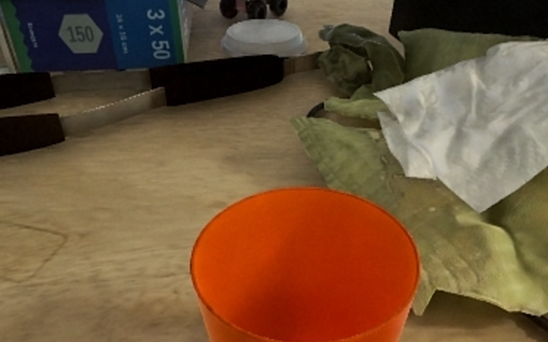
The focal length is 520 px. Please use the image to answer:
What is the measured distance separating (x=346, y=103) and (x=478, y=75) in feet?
0.37

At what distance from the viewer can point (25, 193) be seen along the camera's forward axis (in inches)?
13.80

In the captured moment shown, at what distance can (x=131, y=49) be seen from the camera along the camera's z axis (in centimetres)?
50.8

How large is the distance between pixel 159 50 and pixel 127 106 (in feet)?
0.36

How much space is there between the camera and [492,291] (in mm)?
231

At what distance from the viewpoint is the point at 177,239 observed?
309 millimetres

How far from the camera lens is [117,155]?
1.274 ft

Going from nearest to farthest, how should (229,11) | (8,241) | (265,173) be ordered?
(8,241), (265,173), (229,11)

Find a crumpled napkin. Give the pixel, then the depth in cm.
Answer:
[445,118], 28.9 cm

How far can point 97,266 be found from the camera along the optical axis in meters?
0.29

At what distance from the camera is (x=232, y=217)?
0.644ft

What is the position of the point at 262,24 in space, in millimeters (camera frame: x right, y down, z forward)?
(-11, -159, 582)

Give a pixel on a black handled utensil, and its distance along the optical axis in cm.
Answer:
[224,78], 45.4 cm

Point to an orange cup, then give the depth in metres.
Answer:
(335, 270), 0.218 metres

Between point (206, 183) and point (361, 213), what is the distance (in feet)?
0.58

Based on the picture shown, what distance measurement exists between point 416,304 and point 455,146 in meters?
0.09

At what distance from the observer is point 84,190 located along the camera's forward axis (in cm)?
35.2

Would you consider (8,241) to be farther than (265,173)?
No

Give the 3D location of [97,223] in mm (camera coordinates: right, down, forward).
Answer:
(-106, 32, 323)
